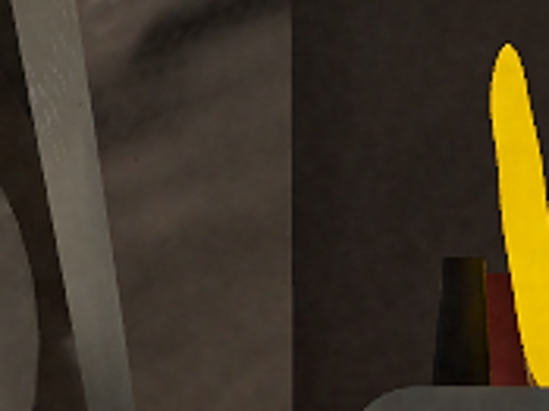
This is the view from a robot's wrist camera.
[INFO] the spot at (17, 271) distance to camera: 48cm
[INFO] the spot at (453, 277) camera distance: 15cm
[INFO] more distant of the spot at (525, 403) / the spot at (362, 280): the spot at (362, 280)
